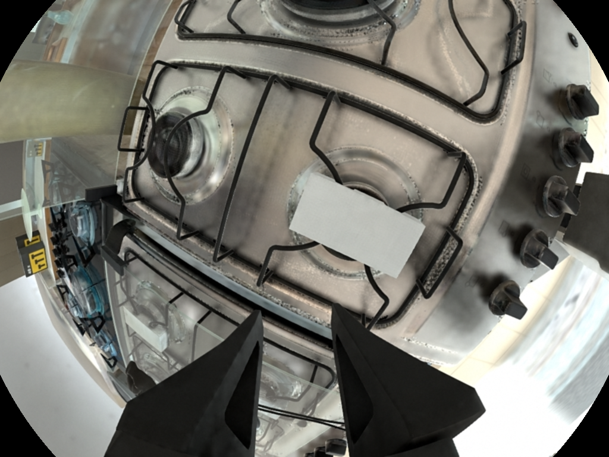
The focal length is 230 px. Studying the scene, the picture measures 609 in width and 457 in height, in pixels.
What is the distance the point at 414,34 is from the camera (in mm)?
149

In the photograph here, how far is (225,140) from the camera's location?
0.217 metres

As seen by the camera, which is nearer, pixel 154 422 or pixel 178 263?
pixel 154 422

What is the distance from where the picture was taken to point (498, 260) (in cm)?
17.8

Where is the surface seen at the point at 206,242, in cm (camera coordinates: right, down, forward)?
(-11.3, 1.6, 25.2)

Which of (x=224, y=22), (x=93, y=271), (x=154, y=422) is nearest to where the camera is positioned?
(x=154, y=422)

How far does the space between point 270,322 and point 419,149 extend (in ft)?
0.817

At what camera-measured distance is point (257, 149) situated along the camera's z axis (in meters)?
0.216

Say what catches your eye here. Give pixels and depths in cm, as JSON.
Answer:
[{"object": "black yellow box", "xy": [41, 250], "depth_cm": 84.6}, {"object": "black stove knob", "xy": [561, 199], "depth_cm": 11.8}]

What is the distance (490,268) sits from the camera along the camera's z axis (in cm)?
18.2

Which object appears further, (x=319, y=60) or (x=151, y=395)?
(x=319, y=60)

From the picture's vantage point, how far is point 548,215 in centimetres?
15.3

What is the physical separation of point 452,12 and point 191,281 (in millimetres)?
408

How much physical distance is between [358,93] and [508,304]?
9.51 inches

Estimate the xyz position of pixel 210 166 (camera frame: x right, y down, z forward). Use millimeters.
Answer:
(-99, -65, 225)

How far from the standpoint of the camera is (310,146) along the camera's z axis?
0.164 metres

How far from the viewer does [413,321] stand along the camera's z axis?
0.214m

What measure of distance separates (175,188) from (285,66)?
0.160 meters
